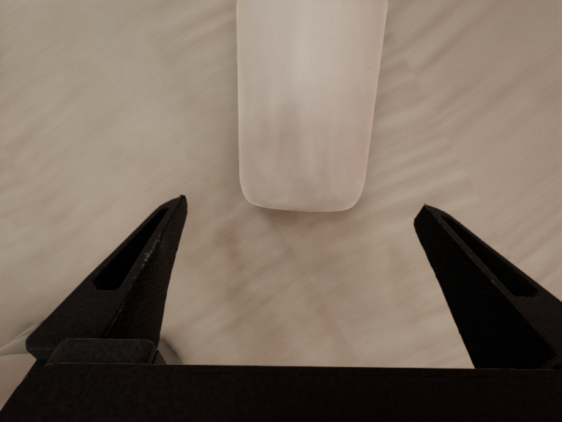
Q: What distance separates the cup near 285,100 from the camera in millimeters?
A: It's 116 mm away.
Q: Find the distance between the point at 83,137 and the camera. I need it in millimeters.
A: Its depth is about 185 mm.
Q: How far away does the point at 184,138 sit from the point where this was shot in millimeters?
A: 185 mm or so.
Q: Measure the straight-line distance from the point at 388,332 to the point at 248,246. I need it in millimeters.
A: The distance is about 120 mm.
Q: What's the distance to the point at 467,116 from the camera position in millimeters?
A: 185 mm, roughly.
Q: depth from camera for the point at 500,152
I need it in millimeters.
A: It's roughly 188 mm from the lens.
